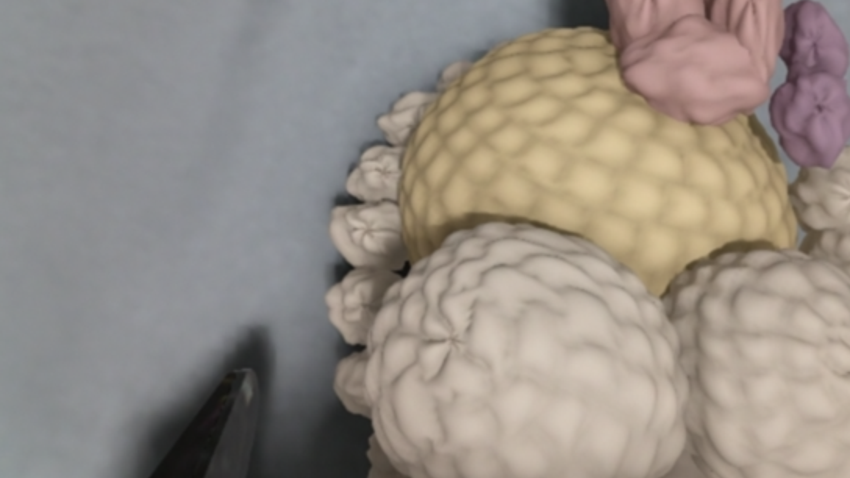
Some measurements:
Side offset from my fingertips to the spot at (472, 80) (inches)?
left: 0.7 inches

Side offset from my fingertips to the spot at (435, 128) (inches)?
left: 0.9 inches

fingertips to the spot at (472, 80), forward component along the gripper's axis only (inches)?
approximately 0.4 inches

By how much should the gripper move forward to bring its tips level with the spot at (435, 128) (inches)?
approximately 0.3 inches

